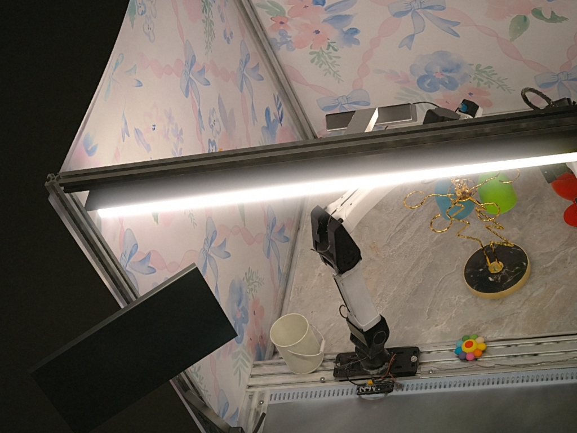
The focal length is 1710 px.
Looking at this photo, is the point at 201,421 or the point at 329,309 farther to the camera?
the point at 329,309

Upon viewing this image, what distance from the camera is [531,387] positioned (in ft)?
12.189

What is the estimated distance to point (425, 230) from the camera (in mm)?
4133

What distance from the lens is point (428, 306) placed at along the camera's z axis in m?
3.970

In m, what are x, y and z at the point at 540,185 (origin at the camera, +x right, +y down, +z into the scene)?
(0.604, -0.075, 4.102)

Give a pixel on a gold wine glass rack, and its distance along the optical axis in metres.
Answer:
(495, 273), 3.939 metres

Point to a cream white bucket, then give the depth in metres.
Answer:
(300, 341), 3.885 metres

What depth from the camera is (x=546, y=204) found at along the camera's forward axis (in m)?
4.054

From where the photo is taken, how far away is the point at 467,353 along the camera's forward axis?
12.540 feet

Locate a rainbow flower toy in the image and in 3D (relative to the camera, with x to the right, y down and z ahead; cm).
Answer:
[465, 350], at (39.5, 30.0, 382.8)

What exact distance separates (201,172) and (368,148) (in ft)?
1.042

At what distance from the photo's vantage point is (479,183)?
12.668 feet

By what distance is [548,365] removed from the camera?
373.9 cm

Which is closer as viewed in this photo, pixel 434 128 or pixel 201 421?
pixel 434 128

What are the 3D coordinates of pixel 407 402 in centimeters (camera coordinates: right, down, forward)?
(26.3, 41.4, 380.5)

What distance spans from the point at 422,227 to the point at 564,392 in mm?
643

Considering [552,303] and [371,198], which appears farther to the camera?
[552,303]

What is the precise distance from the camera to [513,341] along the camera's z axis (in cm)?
381.9

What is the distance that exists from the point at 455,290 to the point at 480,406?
0.347 meters

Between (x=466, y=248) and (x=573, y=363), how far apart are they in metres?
0.456
